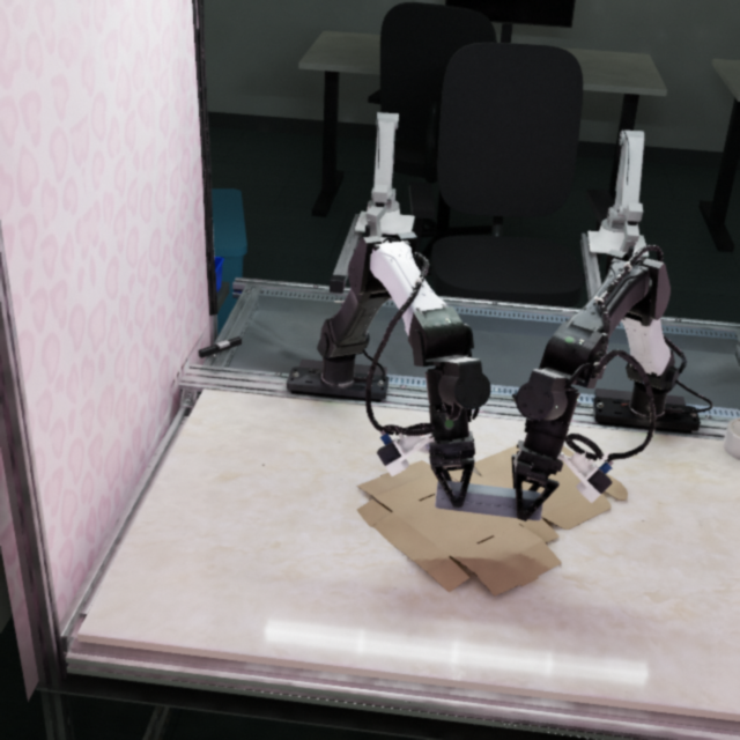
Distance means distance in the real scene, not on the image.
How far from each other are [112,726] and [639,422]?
4.290 feet

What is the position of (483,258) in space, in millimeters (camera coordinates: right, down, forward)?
(373, -366, 3493)

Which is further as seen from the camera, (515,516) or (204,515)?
(204,515)

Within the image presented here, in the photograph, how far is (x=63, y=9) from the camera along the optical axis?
1.431 meters

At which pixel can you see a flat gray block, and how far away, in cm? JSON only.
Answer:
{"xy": [507, 502], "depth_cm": 161.4}

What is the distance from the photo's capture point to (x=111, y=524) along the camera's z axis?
1822 mm

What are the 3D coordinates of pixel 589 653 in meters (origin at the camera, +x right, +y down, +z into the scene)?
(0.313, 0.405, 1.522)

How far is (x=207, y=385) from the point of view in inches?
84.09

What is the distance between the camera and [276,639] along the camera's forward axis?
1.517 metres

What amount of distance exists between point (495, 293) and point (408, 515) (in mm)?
1609

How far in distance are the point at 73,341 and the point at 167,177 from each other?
513 mm

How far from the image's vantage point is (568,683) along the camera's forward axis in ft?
4.819

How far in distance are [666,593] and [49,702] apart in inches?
36.85

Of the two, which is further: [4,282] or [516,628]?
[516,628]

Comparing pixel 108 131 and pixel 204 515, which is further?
pixel 204 515

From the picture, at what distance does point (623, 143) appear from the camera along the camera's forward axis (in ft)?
8.603

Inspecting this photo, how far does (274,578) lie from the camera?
163.2 cm

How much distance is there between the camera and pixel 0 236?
3.960ft
